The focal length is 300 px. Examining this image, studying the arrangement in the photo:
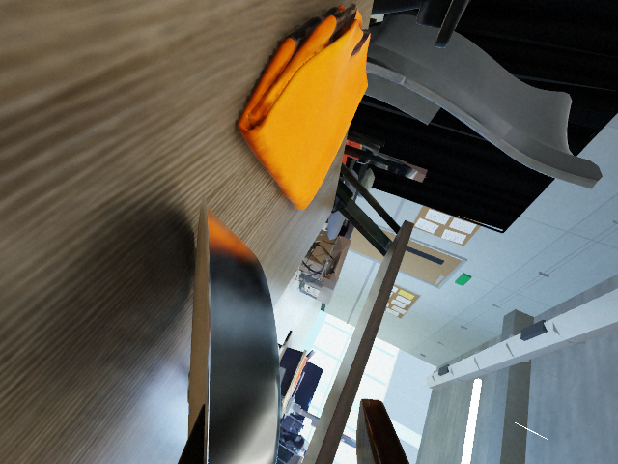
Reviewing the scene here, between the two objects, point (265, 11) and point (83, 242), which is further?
point (265, 11)

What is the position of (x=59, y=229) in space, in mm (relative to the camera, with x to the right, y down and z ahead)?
(-81, -1, 91)

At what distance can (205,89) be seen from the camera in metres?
0.128

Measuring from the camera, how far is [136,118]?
4.02 inches

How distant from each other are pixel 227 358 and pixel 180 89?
0.103 meters

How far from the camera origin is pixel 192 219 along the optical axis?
15.5 cm

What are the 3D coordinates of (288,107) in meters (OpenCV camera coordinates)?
(-0.013, -0.075, 0.178)

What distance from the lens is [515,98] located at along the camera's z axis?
0.877 meters

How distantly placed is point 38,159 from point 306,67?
0.144m

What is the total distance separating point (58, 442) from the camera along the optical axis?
126 mm

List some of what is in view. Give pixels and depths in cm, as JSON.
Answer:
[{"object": "orange cloth", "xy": [297, 147], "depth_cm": 21.7}, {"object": "grey office chair", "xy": [460, 80], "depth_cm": 81.4}, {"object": "steel frying pan", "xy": [223, 367], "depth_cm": 6.7}]

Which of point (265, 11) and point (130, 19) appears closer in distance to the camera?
point (130, 19)

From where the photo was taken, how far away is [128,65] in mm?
92

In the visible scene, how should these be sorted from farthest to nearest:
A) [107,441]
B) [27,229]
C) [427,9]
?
[427,9] → [107,441] → [27,229]

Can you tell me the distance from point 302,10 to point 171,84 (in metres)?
0.113

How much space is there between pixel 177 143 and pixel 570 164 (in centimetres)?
79.2

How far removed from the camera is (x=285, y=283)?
41.0 cm

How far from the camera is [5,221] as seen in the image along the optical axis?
7.7 centimetres
